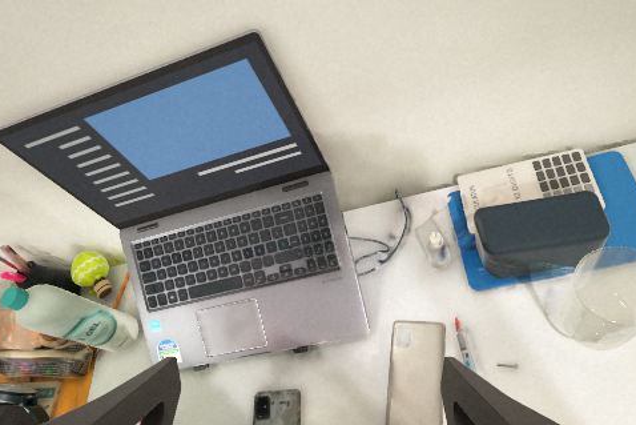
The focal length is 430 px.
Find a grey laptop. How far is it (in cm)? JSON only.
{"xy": [193, 181], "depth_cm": 61.0}
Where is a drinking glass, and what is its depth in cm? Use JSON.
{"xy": [610, 305], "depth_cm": 52.4}
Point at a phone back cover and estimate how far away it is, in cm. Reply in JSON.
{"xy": [406, 371], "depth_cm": 57.7}
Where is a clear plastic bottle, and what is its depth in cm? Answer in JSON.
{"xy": [443, 255], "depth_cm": 58.6}
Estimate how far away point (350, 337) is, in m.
0.61
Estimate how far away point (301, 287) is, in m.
0.62
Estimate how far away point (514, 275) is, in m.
0.58
